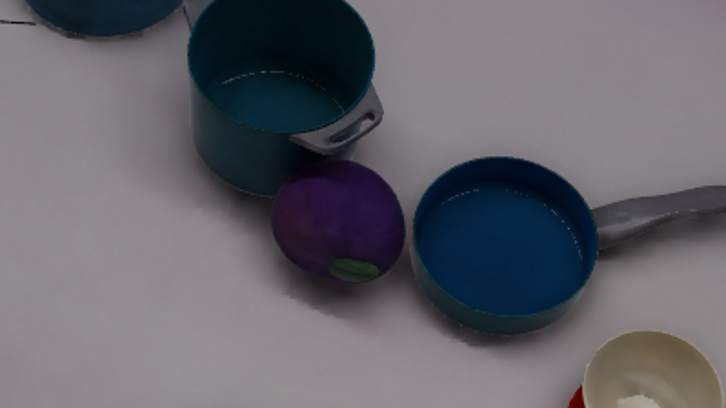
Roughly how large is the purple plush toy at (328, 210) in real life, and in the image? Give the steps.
Physical size ≈ 8.1 cm
Edge pixels: (292, 174), (387, 270)
Size in pixels = √((387 - 292)² + (270 - 174)²) = 135 px
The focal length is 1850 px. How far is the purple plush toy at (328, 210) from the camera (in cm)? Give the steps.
Distance = focal length · physical size / size in pixels = 1850 · 8.1 / 135 = 111.0 cm
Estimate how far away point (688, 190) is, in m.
1.145
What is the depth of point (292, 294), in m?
1.131
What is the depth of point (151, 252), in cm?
114.0
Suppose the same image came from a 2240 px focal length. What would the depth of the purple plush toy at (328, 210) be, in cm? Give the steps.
Distance = focal length · physical size / size in pixels = 2240 · 8.1 / 135 = 134.4 cm
